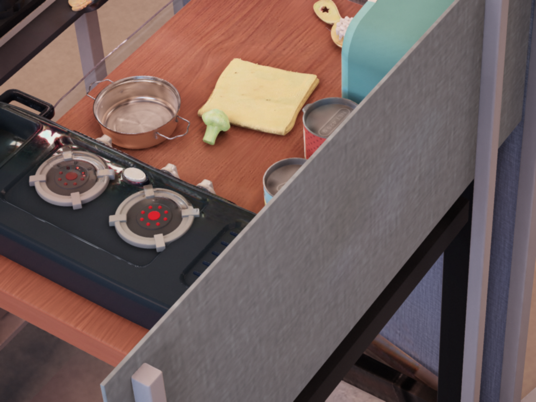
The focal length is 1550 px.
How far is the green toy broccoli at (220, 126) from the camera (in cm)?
174.4
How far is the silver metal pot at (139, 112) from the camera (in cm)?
178.7
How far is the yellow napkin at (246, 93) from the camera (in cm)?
184.6
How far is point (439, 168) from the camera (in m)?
1.705
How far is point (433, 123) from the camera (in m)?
1.638
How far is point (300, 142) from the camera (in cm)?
172.7
